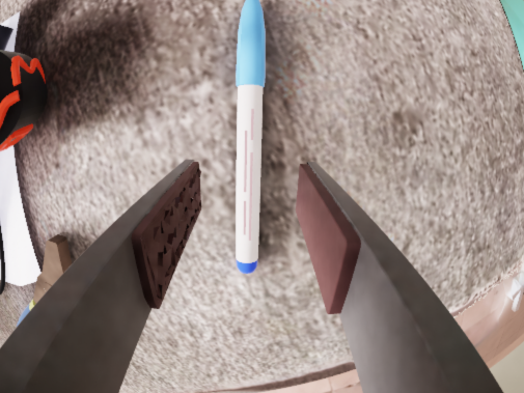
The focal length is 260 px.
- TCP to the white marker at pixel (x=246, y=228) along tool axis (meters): 0.015
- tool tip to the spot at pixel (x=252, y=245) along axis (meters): 0.015
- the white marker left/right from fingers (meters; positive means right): -0.002
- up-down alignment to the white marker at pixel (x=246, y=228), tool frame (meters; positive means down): 0.026
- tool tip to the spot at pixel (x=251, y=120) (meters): 0.032
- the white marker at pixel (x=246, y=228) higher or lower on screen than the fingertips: lower
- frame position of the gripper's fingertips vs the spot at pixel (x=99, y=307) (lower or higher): higher
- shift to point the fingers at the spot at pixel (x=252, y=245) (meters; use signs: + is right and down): (0.001, 0.035)
